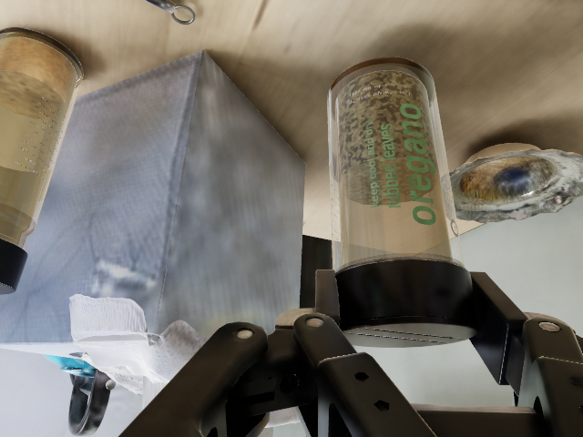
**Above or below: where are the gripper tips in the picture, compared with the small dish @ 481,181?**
below

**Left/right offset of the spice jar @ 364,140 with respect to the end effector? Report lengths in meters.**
left 0.013 meters

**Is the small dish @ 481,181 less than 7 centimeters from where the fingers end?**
no

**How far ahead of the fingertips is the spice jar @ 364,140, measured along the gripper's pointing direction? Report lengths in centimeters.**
around 1.2 centimeters

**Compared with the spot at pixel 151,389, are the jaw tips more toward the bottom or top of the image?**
top

